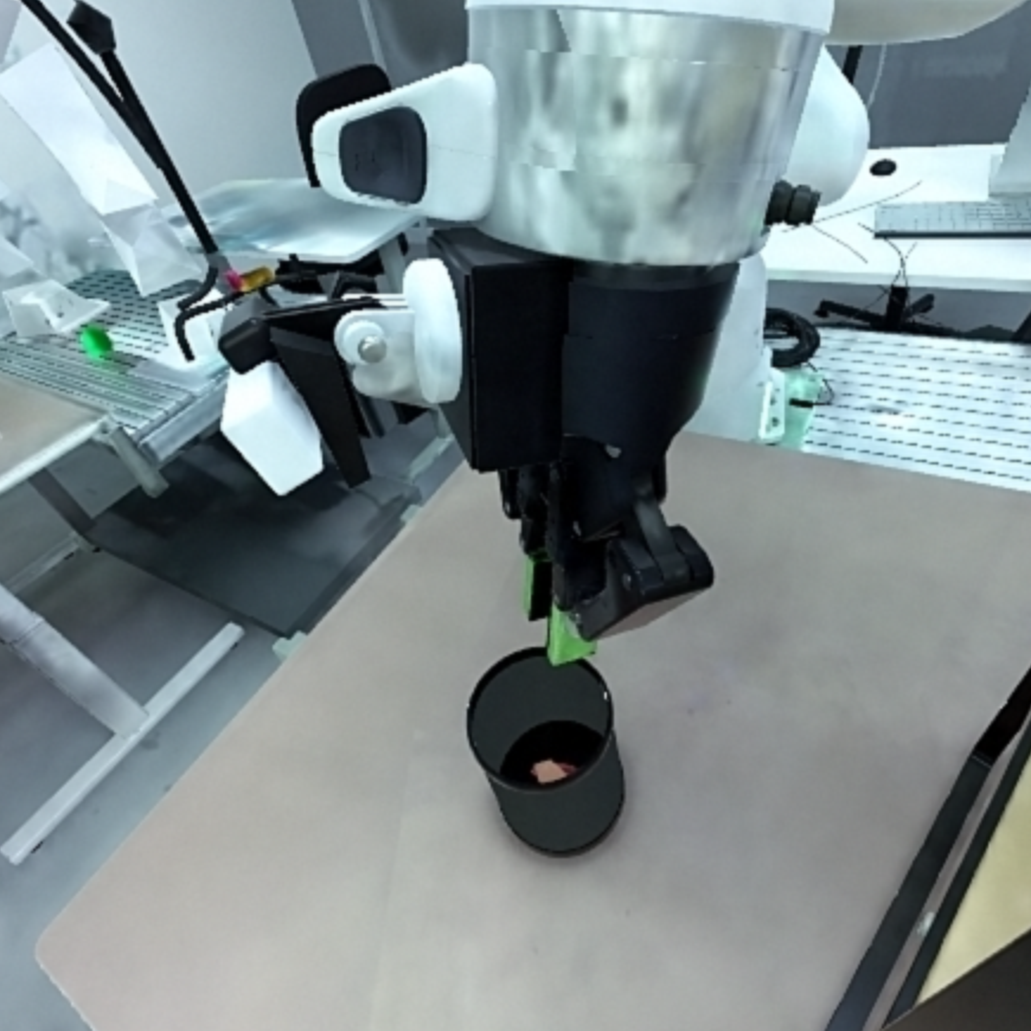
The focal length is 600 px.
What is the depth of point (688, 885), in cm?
33.2
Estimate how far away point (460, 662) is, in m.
0.463
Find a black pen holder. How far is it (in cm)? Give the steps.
Location: (546, 818)
Opposite edges: (509, 654), (599, 845)
Apparent span = sqrt((599 - 509)**2 + (845 - 654)**2) = 211 px
Actual span ~ 12.1 cm
Depth = focal length * actual span / apparent span = 600 * 12.1 / 211 = 34.4 cm
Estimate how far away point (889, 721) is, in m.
0.378
